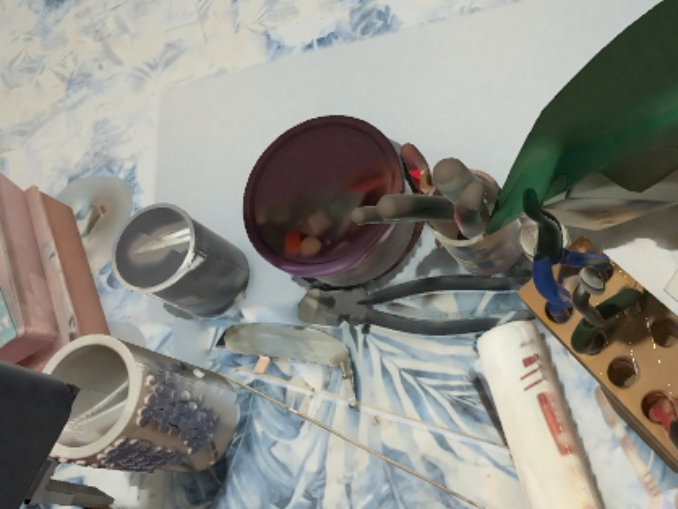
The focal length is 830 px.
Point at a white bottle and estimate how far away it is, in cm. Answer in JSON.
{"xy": [560, 456], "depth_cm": 62.0}
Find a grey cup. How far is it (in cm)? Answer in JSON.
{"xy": [174, 265], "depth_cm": 80.9}
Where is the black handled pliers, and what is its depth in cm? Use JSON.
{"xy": [343, 305], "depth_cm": 75.2}
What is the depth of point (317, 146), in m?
0.744
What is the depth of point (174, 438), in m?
0.668
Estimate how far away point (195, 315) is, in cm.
79.1
